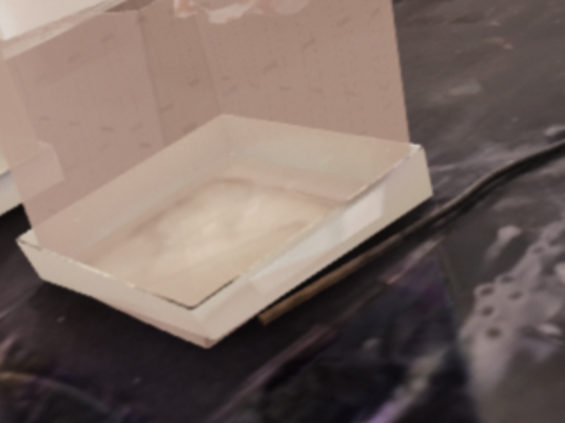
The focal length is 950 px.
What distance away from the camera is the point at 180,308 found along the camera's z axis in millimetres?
264

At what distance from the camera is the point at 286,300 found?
28.0 centimetres

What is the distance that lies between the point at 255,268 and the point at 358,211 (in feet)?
0.140

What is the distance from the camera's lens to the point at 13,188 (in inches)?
15.67

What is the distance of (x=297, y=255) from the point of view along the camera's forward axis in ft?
0.930

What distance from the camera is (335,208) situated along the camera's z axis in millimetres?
289

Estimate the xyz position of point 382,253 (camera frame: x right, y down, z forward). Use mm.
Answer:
(29, 13, 293)

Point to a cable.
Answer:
(400, 237)

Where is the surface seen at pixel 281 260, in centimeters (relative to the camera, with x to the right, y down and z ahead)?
(-0.1, 1.4, 27.9)

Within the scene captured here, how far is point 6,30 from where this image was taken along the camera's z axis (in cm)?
22.6

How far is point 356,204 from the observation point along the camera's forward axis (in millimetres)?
296

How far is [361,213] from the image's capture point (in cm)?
29.8
